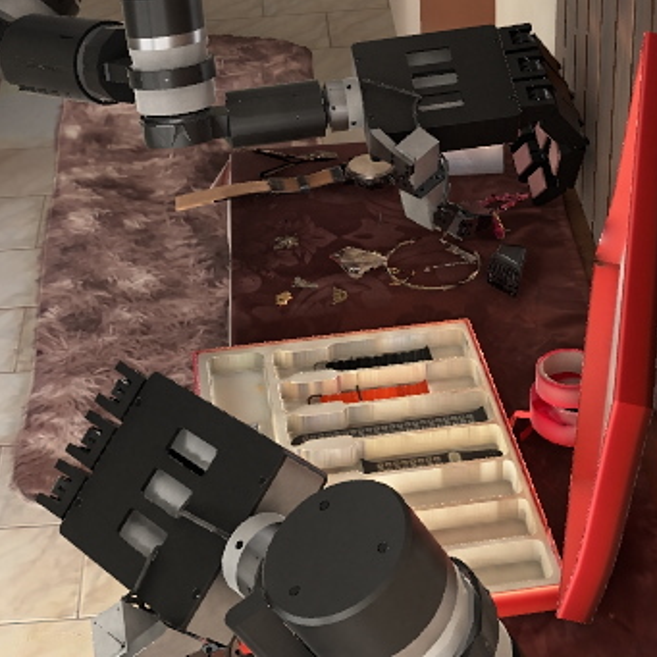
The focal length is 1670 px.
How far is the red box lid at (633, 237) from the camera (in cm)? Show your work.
Physical size: about 38.7 cm
Edge pixels: (594, 616), (655, 33)
Size in pixels = sqrt((655 - 594)^2 + (616 - 33)^2) = 586 px
Depth = focal length * physical size / size in pixels = 1670 * 38.7 / 586 = 110.3 cm
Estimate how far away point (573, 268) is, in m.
1.465
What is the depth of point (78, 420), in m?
3.027
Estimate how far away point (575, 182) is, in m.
1.521
